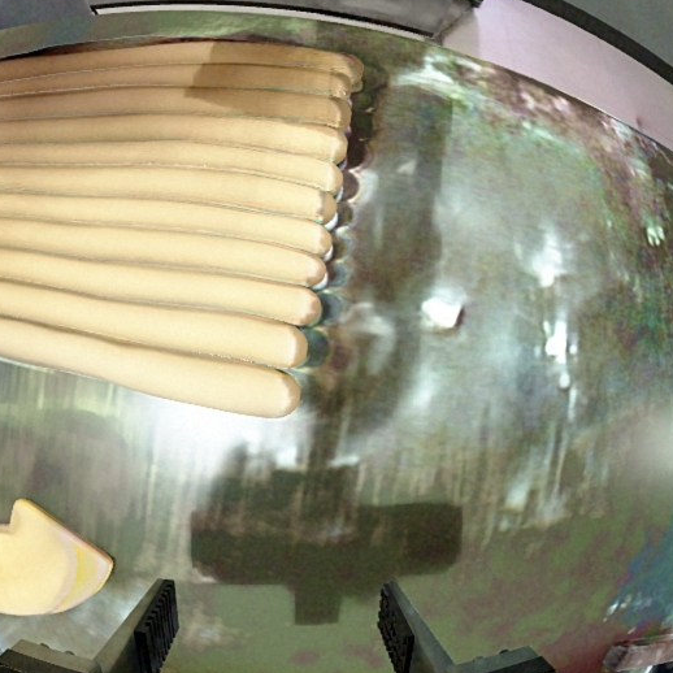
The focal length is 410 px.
Q1. Give me the range from the camera to the dough roll near (101, 313). Report lengths in centimeters. Digits only.
A1. 19.9

Q2. dist the spot at pixel (151, 667) to the dough roll near (101, 313), in centimeters? Digits only.
A2. 17.6

Q3. I want to know how far the spot at pixel (211, 185) is from the camera. Report lengths in centimeters. Digits only.
A3. 21.4

Q4. what is distance of the spot at pixel (151, 667) to the camera
Report lengths in centimeters. Digits only.
A4. 9.1

